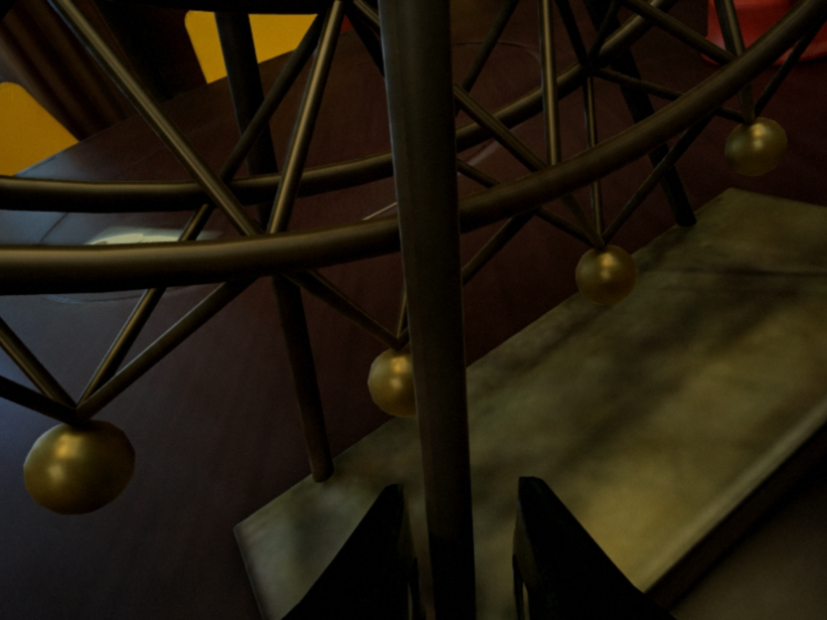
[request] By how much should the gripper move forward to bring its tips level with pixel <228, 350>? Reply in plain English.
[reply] Roughly 16.5 centimetres.
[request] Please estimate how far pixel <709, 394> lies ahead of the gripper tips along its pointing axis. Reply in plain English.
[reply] Pixel <709, 394> is 4.6 centimetres ahead.
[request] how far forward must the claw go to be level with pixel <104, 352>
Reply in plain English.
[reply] Around 19.8 centimetres to go.
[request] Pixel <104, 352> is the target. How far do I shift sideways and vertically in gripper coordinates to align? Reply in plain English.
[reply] The alignment correction needed for pixel <104, 352> in the end effector's frame is 18.4 centimetres to the left and 7.5 centimetres down.
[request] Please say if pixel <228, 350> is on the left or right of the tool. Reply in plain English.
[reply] left
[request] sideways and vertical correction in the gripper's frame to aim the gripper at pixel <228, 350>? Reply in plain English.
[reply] It's 10.4 centimetres to the left and 5.7 centimetres down in the gripper's frame.
